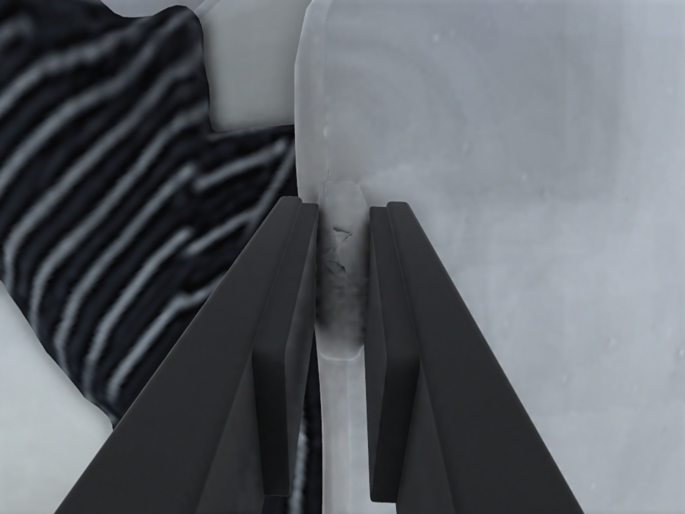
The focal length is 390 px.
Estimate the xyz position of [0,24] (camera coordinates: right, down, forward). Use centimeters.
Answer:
(-10.2, -6.9, 11.5)

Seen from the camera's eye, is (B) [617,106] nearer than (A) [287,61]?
Yes

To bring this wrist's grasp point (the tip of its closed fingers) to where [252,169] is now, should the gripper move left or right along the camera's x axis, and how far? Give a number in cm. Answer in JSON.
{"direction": "left", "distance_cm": 2.9}

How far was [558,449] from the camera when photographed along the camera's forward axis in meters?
0.103

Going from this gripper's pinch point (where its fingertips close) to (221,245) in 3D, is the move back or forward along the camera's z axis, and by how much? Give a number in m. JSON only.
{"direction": "forward", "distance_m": 0.051}

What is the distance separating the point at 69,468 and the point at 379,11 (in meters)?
0.170

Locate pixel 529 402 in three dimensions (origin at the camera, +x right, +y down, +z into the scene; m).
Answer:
(0.049, 0.038, 0.101)

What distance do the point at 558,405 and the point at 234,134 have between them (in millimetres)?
126

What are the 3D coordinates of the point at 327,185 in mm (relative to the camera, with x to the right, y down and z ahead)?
(-3, -13, 72)

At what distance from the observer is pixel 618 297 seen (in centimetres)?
10.4

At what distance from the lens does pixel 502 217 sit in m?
0.100

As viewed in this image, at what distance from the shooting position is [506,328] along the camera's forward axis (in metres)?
0.100

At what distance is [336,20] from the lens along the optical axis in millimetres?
92

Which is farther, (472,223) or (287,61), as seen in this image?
(287,61)

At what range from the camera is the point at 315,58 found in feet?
0.302

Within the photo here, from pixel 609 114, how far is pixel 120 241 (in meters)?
0.145

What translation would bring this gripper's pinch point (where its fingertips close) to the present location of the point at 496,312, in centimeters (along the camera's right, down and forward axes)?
(4.0, 1.4, 2.4)

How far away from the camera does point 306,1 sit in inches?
5.44

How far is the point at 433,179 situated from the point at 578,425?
77 mm

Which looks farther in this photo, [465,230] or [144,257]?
[144,257]

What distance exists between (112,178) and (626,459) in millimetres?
171

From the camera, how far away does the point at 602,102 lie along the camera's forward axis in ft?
0.333

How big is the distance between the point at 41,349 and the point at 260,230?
119 millimetres

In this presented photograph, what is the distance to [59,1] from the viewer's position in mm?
118

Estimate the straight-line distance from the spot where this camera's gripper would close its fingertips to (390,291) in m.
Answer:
0.032
